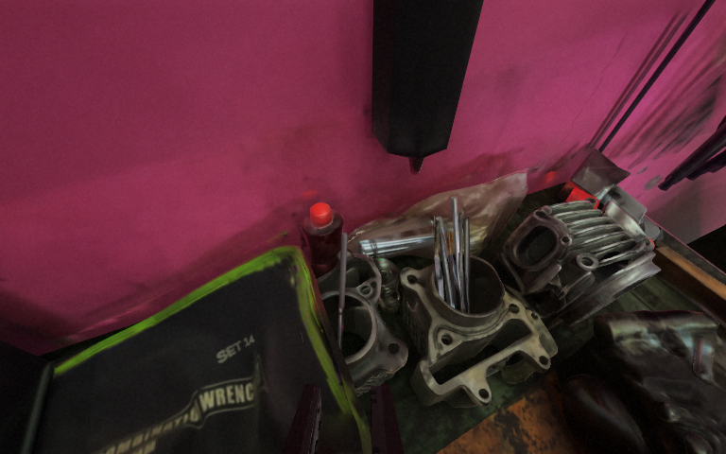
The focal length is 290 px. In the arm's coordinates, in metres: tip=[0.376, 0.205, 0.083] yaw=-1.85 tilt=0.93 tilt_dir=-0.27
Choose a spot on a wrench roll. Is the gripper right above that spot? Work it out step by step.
Wrench roll: at (112, 377)
Spot straight below the gripper: (355, 434)
Offset right in the picture: about -0.220 m
Offset up in the picture: about 0.044 m
Picture right, in the arm's axes = (cos(yaw), sin(yaw)) = (cos(-1.85), sin(-1.85)) = (-0.276, -0.961)
Picture up, in the arm's axes = (-sin(yaw), cos(yaw)) = (0.961, -0.276)
Move = offset right * picture right + offset up * picture up = -0.220 * (-0.276, -0.961) + 0.044 * (0.961, -0.276) = (0.103, 0.199) m
Target = tip + move = (0.376, 0.205) + (0.103, 0.199) = (0.479, 0.404) m
Distance to move = sqrt(0.103^2 + 0.199^2) = 0.224 m
Lined up (within 0.02 m)? 0.224 >= 0.02, so no
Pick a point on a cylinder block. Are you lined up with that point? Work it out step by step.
Cylinder block: at (441, 323)
Spot straight below the gripper: (355, 434)
Offset right in the picture: about 0.075 m
Offset up in the picture: about 0.082 m
Picture right, in the arm's axes = (cos(yaw), sin(yaw)) = (cos(-1.85), sin(-1.85)) = (-0.276, -0.961)
Picture up, in the arm's axes = (-sin(yaw), cos(yaw)) = (0.961, -0.276)
Move = offset right * picture right + offset up * picture up = 0.075 * (-0.276, -0.961) + 0.082 * (0.961, -0.276) = (0.058, -0.095) m
Target = tip + move = (0.376, 0.205) + (0.058, -0.095) = (0.434, 0.110) m
Distance to move = sqrt(0.058^2 + (-0.095)^2) = 0.111 m
Lined up (within 0.02 m)? 0.111 >= 0.02, so no
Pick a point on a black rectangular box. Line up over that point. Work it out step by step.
Black rectangular box: at (423, 75)
Spot straight below the gripper: (355, 434)
Offset right in the picture: about 0.043 m
Offset up in the picture: about 0.168 m
Picture right, in the arm's axes = (cos(yaw), sin(yaw)) = (cos(-1.85), sin(-1.85)) = (-0.276, -0.961)
Picture up, in the arm's axes = (-sin(yaw), cos(yaw)) = (0.961, -0.276)
Move = offset right * picture right + offset up * picture up = 0.043 * (-0.276, -0.961) + 0.168 * (0.961, -0.276) = (0.150, -0.088) m
Target = tip + move = (0.376, 0.205) + (0.150, -0.088) = (0.526, 0.117) m
Distance to move = sqrt(0.150^2 + (-0.088)^2) = 0.174 m
Lined up before the move (within 0.02 m)? 0.174 >= 0.02, so no
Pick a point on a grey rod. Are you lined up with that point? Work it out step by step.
Grey rod: at (344, 261)
Spot straight below the gripper: (355, 434)
Offset right in the picture: about -0.009 m
Offset up in the picture: about 0.107 m
Picture right, in the arm's axes = (cos(yaw), sin(yaw)) = (cos(-1.85), sin(-1.85)) = (-0.276, -0.961)
Picture up, in the arm's axes = (-sin(yaw), cos(yaw)) = (0.961, -0.276)
Move = offset right * picture right + offset up * picture up = -0.009 * (-0.276, -0.961) + 0.107 * (0.961, -0.276) = (0.105, -0.021) m
Target = tip + move = (0.376, 0.205) + (0.105, -0.021) = (0.481, 0.184) m
Distance to move = sqrt(0.105^2 + (-0.021)^2) = 0.107 m
Lined up (within 0.02 m)? 0.107 >= 0.02, so no
